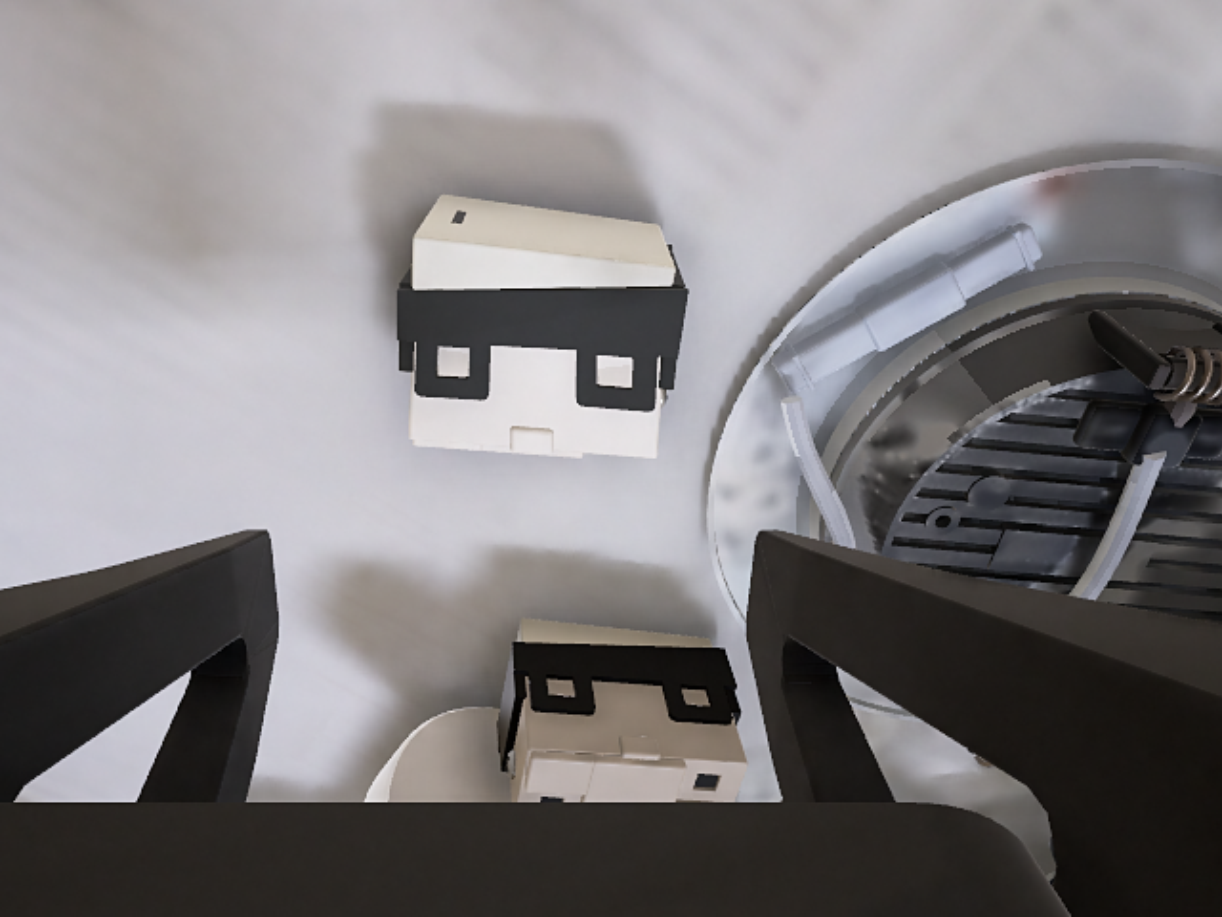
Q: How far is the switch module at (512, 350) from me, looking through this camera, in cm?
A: 14.9 centimetres, roughly.
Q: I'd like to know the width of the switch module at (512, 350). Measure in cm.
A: I'd estimate 4.2 centimetres.
